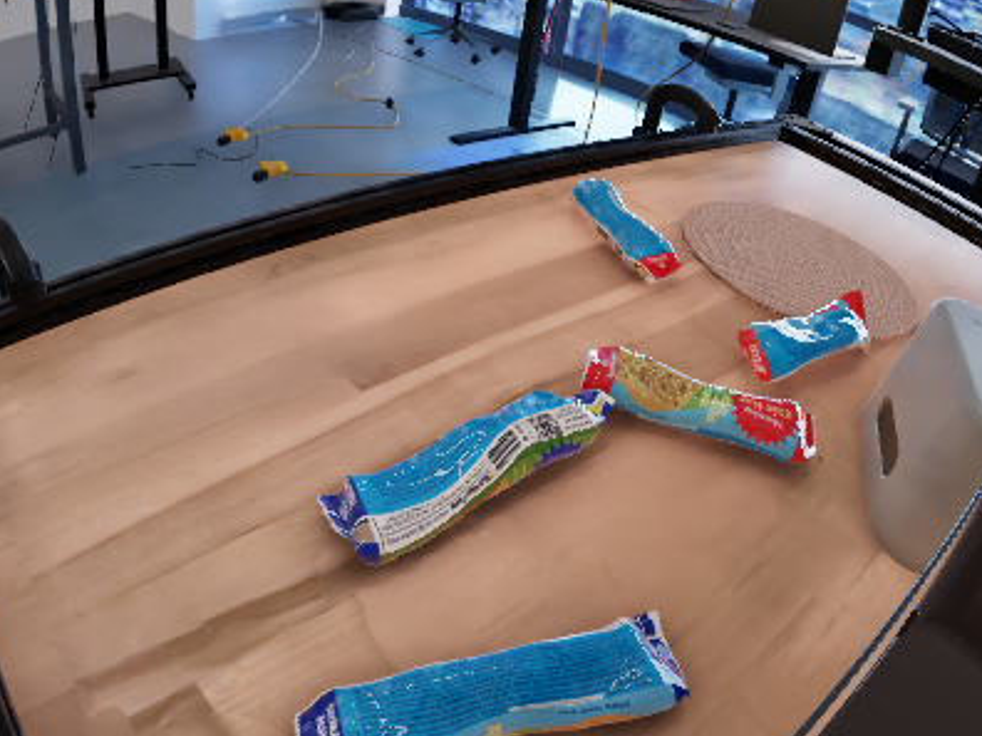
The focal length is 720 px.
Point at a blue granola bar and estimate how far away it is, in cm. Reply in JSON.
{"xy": [425, 506], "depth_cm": 26.7}
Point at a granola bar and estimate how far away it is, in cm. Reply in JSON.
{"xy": [665, 402], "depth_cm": 33.8}
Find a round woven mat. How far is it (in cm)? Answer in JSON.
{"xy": [779, 241], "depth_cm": 53.8}
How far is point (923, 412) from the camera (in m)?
0.302
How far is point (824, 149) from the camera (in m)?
0.749
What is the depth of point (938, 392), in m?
0.293
